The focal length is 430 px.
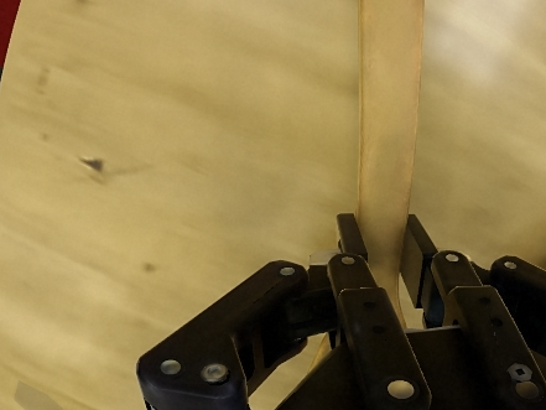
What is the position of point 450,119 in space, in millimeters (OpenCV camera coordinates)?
(88, -43, 198)

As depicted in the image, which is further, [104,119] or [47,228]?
[47,228]

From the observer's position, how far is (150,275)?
245 millimetres

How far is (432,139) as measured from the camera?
202mm

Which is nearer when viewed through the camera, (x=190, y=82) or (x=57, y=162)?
(x=190, y=82)

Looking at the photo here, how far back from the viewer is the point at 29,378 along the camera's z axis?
0.296 meters

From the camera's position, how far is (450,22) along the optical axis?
18.0 cm

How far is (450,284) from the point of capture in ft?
0.356

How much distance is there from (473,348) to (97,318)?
0.807 ft

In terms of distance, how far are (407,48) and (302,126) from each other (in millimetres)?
82

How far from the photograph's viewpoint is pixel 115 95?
0.205 metres

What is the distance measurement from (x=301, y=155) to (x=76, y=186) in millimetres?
128

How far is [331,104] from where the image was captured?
200mm

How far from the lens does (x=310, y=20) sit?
0.609ft

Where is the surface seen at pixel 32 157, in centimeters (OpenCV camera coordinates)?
(-14.0, -2.8, 22.1)

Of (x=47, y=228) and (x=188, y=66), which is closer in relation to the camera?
(x=188, y=66)
